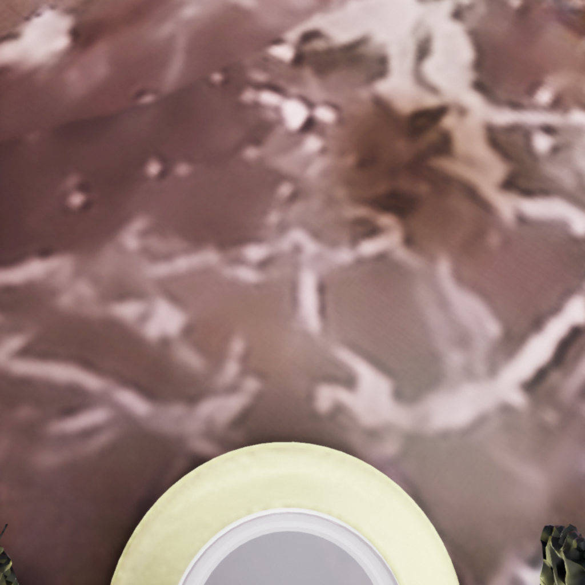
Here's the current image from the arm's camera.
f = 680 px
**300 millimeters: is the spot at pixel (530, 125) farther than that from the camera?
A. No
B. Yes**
A

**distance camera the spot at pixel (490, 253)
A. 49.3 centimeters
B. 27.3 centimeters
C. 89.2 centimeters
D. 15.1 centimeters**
D

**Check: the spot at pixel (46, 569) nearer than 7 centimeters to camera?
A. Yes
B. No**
B

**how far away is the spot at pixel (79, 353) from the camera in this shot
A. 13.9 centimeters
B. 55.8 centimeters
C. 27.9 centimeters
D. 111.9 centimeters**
A

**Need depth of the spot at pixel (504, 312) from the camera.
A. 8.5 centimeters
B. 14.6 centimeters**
B

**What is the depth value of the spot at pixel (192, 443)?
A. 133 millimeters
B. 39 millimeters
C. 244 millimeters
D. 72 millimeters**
A

